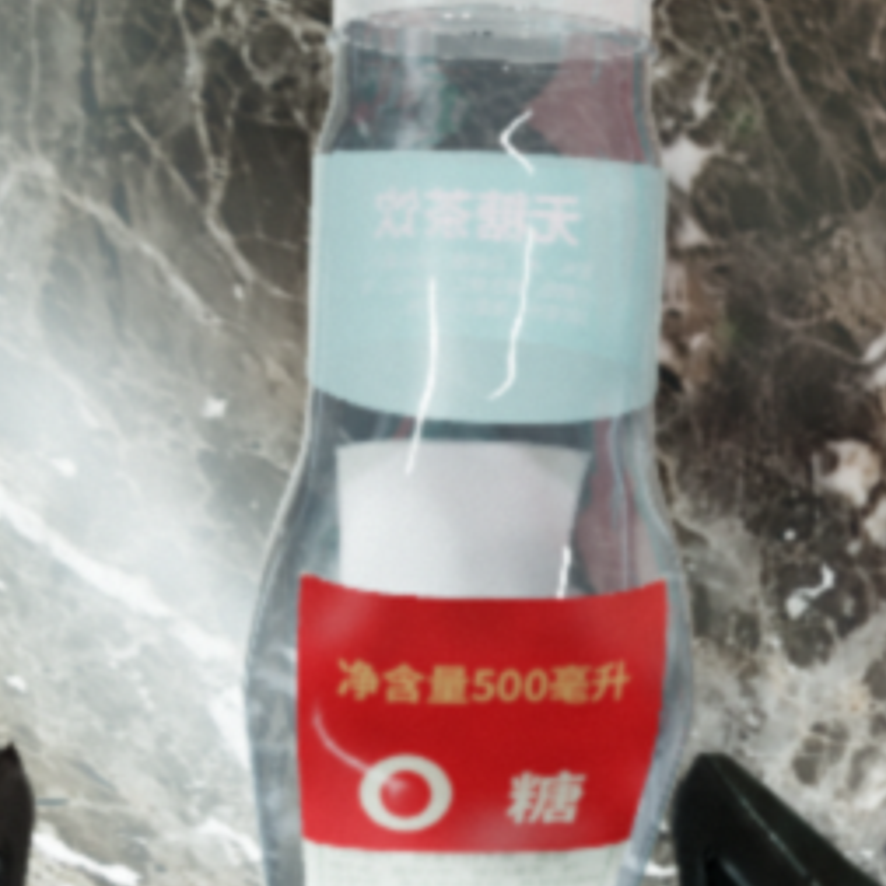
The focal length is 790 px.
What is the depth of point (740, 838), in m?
0.08
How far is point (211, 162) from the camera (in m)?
0.12
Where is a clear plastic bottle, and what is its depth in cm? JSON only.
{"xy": [471, 162], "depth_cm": 7.1}
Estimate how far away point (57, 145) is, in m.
0.12
